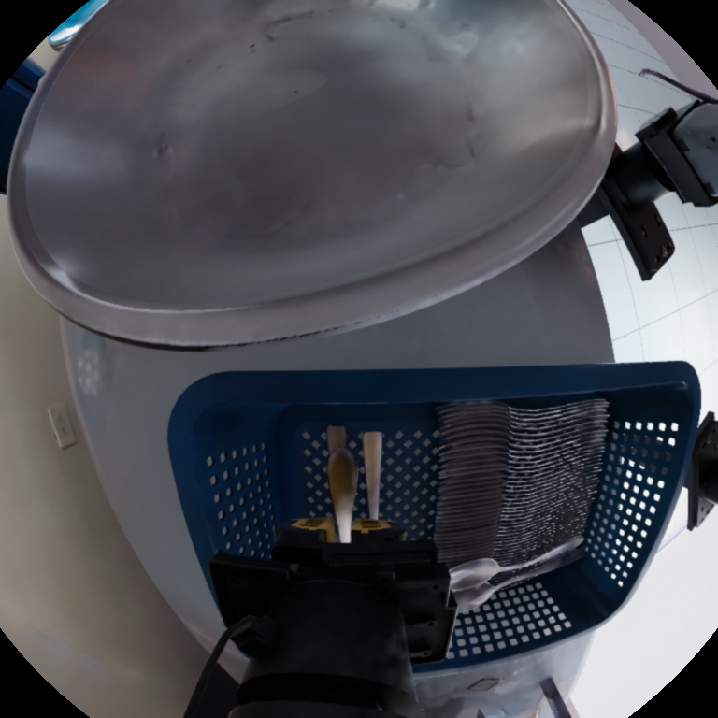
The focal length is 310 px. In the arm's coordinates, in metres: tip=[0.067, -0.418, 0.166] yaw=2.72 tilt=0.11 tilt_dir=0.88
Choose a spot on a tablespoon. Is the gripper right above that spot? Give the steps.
Tablespoon: pixel (469, 580)
Spot straight below the gripper: (350, 485)
Gap right in the picture ~ 0.111 m
Gap up in the picture ~ -0.088 m
Picture right, in the arm's axes = (cos(yaw), sin(yaw)) = (cos(2.72), sin(2.72)) = (-0.912, 0.409)
Picture up, in the arm's axes = (-sin(yaw), cos(yaw)) = (-0.409, -0.912)
Move = gap right * picture right + gap up * picture up = 0.111 * (-0.912, 0.409) + (-0.088) * (-0.409, -0.912) = (-0.065, 0.126) m
Goal = tip + move = (0.067, -0.418) + (-0.065, 0.126) = (0.002, -0.292) m
Distance to move = sqrt((-0.065)**2 + 0.126**2) = 0.142 m
Lined up (within 0.02 m)? 0.142 >= 0.02, so no
